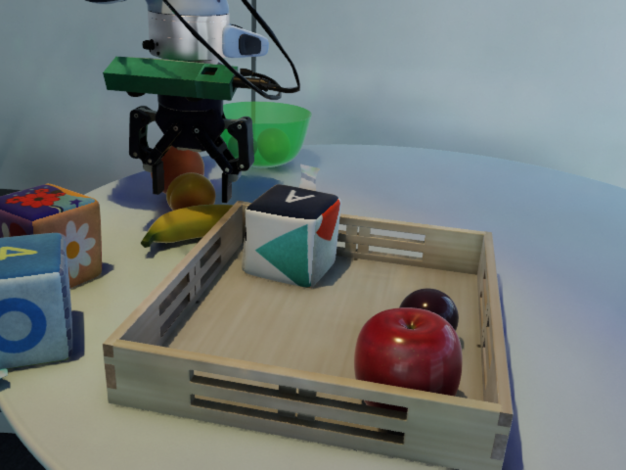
**Question:** Which is the far one, the surface at (317, 300) or the blue number cube near (21, 316)?
**Answer:** surface at (317, 300)

**Question:** So which is further, the wooden tray near (284, 358) or the surface at (420, 167)?
**Answer:** surface at (420, 167)

**Question:** Between the surface at (38, 244) and the surface at (185, 442), which is further from where the shot was taken?
**Answer:** surface at (38, 244)

